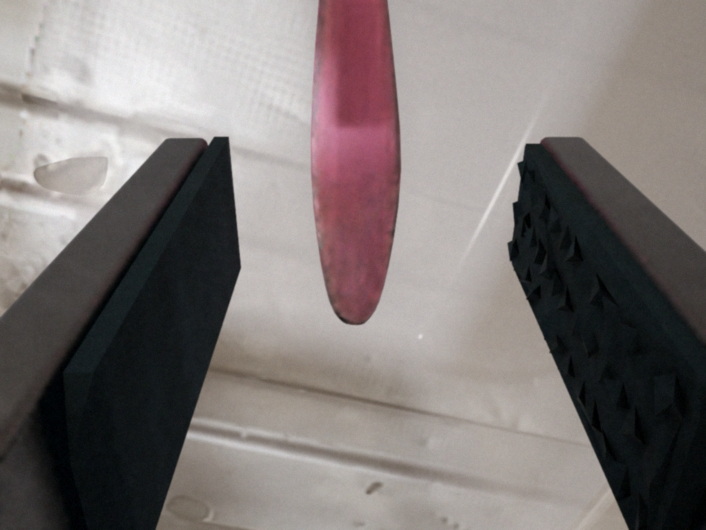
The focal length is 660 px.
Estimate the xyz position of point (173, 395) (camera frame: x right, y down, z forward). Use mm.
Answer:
(-17, 12, 62)

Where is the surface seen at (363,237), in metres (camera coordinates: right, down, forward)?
(0.002, -0.006, 0.154)

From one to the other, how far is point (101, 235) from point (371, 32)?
0.285 ft

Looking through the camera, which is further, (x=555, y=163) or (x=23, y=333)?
(x=555, y=163)

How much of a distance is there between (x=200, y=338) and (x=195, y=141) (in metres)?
0.029

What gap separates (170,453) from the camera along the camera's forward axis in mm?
61

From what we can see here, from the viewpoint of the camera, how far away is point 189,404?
0.068m

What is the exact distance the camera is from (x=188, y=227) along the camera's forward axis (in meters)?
0.068

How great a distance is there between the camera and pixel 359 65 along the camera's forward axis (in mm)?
135

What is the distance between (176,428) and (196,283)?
16mm

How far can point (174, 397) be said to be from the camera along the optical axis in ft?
0.206

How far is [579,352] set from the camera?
67 mm

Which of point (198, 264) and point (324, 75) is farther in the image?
point (324, 75)

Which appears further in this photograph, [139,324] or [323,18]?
[323,18]

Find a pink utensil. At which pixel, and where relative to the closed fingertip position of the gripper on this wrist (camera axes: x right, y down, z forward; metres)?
(361,239), offset (-0.001, 0.003, 0.060)

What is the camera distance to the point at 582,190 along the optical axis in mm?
73

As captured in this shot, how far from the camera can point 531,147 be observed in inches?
3.44
